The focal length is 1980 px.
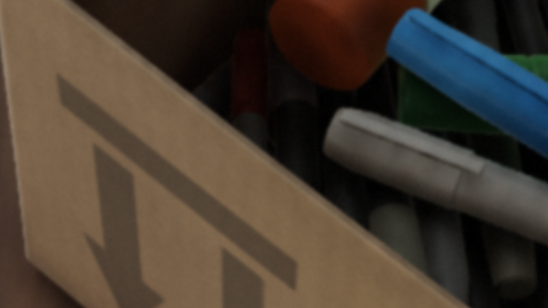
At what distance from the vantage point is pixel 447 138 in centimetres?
42.6

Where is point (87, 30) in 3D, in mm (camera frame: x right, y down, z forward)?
(-32, -21, 342)

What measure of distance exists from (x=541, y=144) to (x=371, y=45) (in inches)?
1.68

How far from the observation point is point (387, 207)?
402 millimetres

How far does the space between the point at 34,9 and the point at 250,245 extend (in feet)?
0.186

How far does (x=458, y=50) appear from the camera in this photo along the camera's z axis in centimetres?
39.5

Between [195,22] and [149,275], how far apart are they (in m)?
0.068

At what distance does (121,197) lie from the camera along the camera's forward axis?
37.8 centimetres

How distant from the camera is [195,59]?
44.6 cm

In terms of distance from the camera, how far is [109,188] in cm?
38.0

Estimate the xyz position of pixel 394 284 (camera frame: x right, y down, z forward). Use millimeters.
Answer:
(20, 21, 319)

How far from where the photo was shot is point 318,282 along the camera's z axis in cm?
33.8

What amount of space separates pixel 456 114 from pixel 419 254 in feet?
0.108

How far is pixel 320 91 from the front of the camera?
0.426 meters
